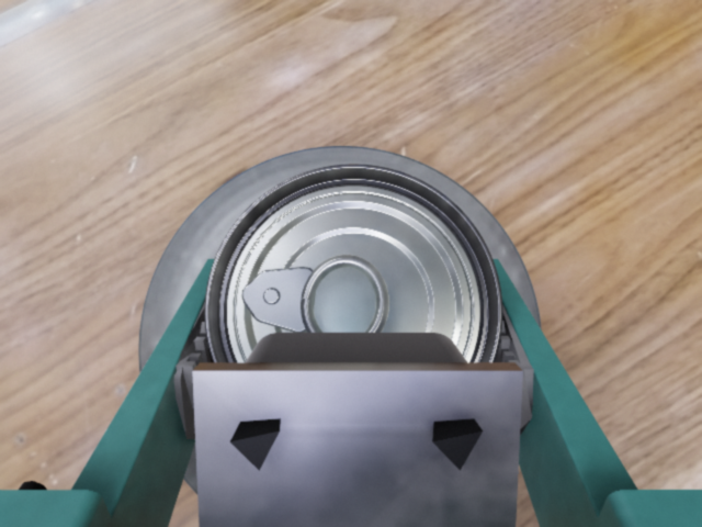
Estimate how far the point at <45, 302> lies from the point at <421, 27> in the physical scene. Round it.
Roughly 23 cm.
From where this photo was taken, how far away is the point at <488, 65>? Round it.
Roughly 25 cm.
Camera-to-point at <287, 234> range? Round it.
Roughly 12 cm.
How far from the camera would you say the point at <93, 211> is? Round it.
Roughly 23 cm.
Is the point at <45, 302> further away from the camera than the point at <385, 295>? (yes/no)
Yes.
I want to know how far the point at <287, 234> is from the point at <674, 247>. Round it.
Roughly 20 cm.
